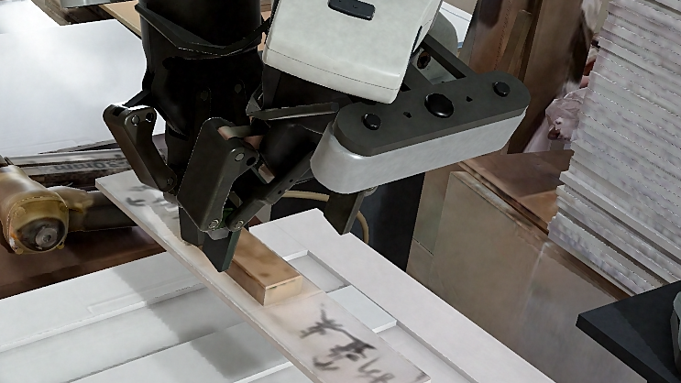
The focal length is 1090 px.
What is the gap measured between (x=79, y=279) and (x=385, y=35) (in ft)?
1.37

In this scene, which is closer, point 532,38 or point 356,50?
point 356,50

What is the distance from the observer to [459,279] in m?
2.38

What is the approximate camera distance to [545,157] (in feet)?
7.79

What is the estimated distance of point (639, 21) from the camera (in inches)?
70.40

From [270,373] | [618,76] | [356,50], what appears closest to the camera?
[356,50]

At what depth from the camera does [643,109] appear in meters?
1.82

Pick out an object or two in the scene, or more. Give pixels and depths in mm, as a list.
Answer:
- board (265, 289): 665 mm

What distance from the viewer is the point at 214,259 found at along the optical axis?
0.64 meters

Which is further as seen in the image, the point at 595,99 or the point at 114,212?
the point at 595,99

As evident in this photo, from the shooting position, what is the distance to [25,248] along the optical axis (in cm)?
88.3

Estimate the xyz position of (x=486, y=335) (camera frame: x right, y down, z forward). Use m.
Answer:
(0.110, 0.109, 0.830)

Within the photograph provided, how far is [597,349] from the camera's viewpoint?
2.05 m

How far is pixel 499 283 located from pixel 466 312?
14.1cm

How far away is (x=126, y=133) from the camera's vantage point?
649 millimetres

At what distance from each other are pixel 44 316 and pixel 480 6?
5.986ft

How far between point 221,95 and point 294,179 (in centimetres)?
11.2

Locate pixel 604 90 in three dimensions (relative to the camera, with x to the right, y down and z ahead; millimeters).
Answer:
(446, -171, 1879)
